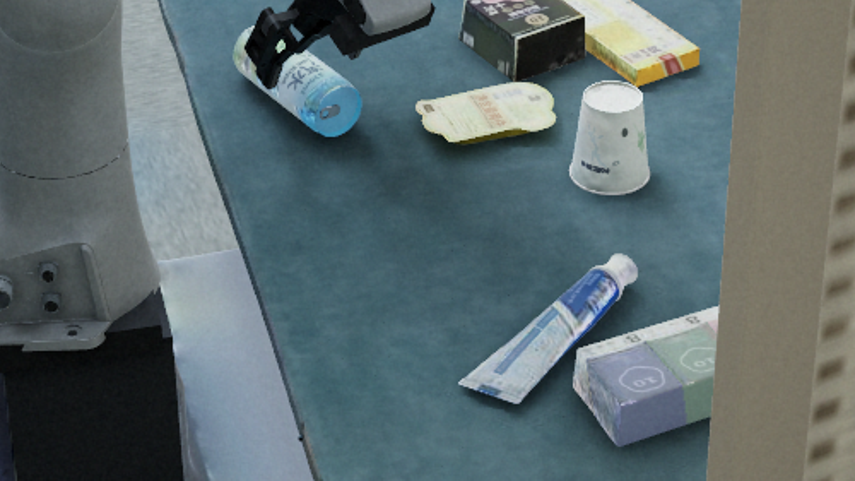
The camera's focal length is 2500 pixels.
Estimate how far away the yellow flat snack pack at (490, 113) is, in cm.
242.2
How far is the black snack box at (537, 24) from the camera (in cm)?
243.5
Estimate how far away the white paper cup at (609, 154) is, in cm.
221.7
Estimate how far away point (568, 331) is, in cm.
200.9
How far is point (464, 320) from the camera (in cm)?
205.9
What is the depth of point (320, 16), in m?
2.194
